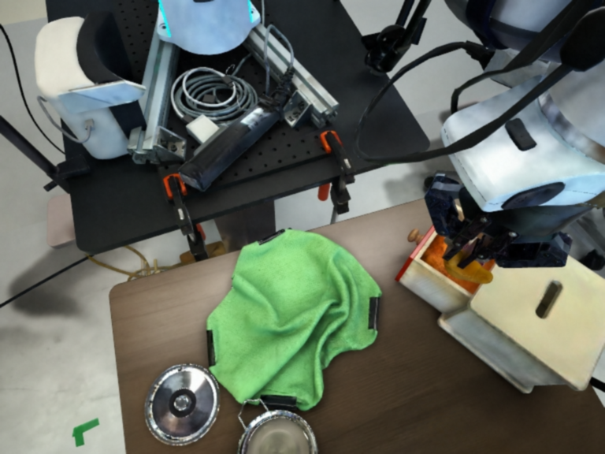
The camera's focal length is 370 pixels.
From the lens, the cream-white curved block at column 83, row 68 is about 0.503 metres away.
From the lens, the silver pot lid at column 190, row 388 is about 0.491 metres away.
From the lens, the green cloth at column 284, row 350 is about 0.493 metres away.
From the lens, the wooden box at column 561, row 337 is about 0.434 metres away.
From the lens, the silver metal pot at column 291, row 436 is about 0.475 metres away.
From the lens, the long black bar at column 242, row 130 is about 0.567 metres away.
distance from the silver pot lid at column 190, row 388 to the silver metal pot at column 291, row 436 is roughly 0.149 metres
